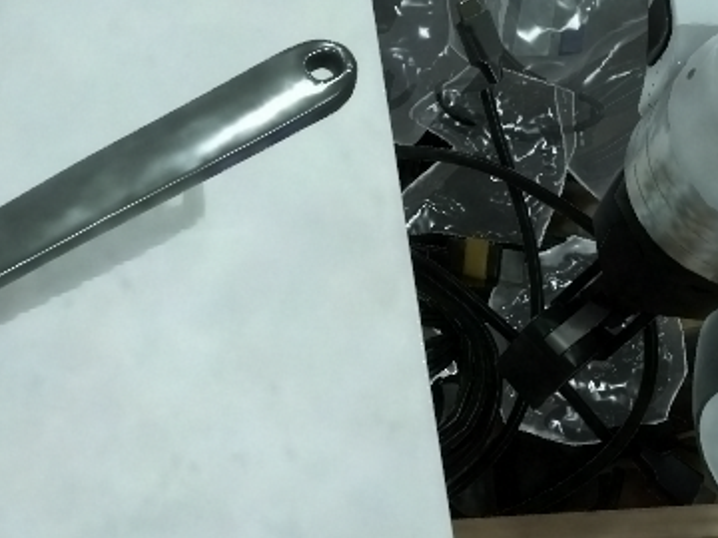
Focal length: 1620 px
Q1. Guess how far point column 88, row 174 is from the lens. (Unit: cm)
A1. 50.5 centimeters

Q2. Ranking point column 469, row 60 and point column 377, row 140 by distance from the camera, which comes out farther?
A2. point column 469, row 60

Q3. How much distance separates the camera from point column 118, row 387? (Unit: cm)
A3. 59.9 centimeters

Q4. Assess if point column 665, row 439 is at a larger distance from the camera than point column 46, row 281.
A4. yes

